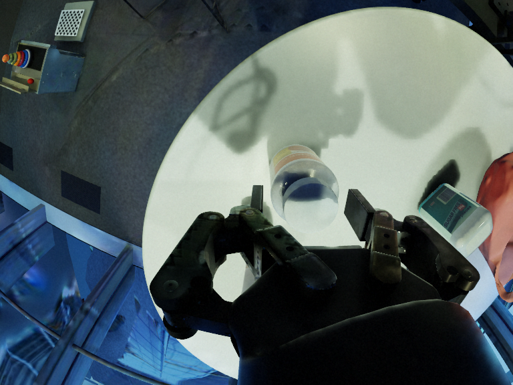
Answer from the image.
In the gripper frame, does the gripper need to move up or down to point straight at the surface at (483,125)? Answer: Up
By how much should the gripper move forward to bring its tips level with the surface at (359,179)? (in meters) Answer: Around 0.082 meters
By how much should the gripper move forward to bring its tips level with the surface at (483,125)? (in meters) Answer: Around 0.083 meters
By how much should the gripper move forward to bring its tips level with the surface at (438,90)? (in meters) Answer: Around 0.085 meters
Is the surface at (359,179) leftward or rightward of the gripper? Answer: Right
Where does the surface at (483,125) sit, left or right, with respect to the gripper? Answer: Right
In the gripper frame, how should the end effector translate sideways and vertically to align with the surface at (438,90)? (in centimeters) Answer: Right 18.1 centimeters; up 10.1 centimeters
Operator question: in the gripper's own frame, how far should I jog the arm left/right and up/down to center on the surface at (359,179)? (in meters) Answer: Right 0.080 meters; down 0.017 meters
